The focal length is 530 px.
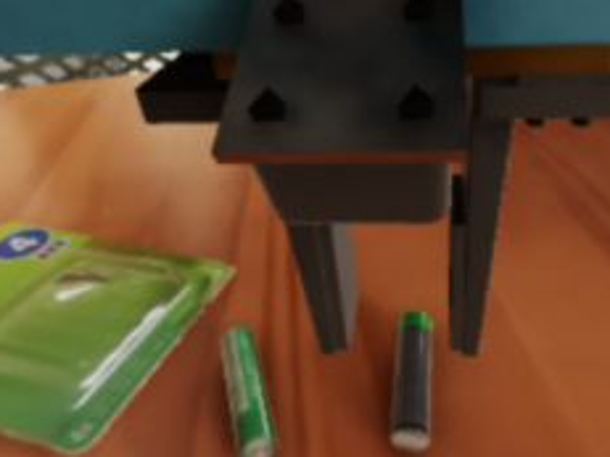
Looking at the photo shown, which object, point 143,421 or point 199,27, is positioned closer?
point 199,27

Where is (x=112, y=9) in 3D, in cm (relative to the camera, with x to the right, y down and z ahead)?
(-2.8, -3.4, 8.8)

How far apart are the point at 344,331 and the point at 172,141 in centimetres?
22.5

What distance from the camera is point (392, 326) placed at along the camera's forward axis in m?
0.181

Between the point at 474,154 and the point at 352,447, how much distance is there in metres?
0.090

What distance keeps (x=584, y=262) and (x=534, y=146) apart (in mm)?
98

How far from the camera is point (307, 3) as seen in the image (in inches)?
2.70

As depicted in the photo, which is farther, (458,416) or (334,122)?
(458,416)

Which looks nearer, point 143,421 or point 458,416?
point 458,416

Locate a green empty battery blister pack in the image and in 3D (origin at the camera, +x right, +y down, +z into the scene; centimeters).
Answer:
(69,328), at (-7.1, 3.1, 18.9)

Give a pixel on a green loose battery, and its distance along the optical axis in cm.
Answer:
[252, 450], 14.6 cm

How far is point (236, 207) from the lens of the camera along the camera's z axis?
26.0cm

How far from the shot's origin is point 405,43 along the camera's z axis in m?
0.062

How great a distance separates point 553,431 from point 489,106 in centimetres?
9.9

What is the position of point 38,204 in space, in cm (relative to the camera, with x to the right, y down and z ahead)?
(-12.4, -1.2, 29.0)

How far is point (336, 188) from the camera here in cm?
6.4

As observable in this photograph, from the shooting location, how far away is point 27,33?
93mm

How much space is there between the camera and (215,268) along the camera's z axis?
0.728 feet

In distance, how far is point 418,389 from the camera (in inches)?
5.74
